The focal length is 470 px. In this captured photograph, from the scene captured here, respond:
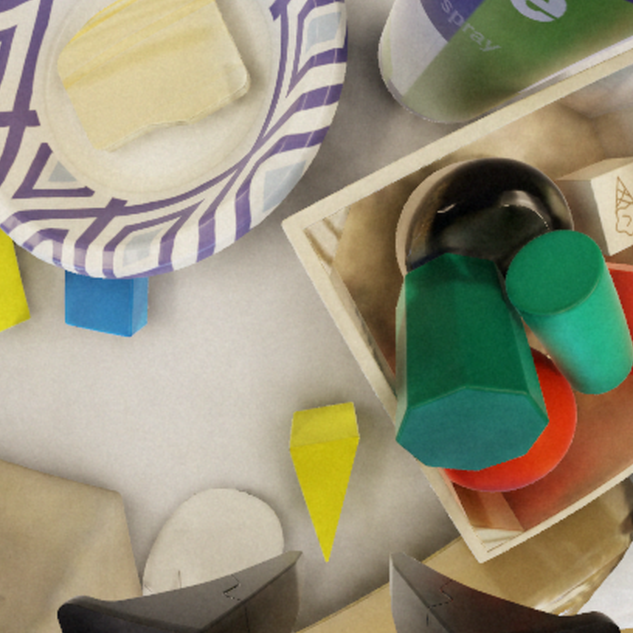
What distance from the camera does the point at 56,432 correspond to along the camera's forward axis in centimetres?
19.9

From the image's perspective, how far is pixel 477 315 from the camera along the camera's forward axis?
0.389 feet

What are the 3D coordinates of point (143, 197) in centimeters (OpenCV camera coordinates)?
(-6.6, -4.2, 16.4)

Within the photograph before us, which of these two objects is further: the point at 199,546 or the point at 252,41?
the point at 199,546

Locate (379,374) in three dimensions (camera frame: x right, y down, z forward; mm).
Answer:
(16, 15, 122)

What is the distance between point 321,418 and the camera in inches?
7.14

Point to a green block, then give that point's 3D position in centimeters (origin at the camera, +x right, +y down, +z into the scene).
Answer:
[464, 317], at (3.8, 0.1, 11.8)

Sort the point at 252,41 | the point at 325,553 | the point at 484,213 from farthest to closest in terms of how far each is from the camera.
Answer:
the point at 325,553, the point at 252,41, the point at 484,213

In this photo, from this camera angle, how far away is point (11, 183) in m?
0.14

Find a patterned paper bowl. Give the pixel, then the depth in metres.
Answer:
[58, 179], 0.157 metres

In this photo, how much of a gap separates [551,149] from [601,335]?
85 millimetres

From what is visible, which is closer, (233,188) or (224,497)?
(233,188)

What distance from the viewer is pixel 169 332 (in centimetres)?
18.5

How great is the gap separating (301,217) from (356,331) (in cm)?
3.2

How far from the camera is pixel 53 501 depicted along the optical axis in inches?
7.28

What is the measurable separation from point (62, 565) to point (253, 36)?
217mm

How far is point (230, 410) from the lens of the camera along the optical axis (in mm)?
193

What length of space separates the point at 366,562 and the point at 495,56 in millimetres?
223

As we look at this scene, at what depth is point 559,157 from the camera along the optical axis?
161mm
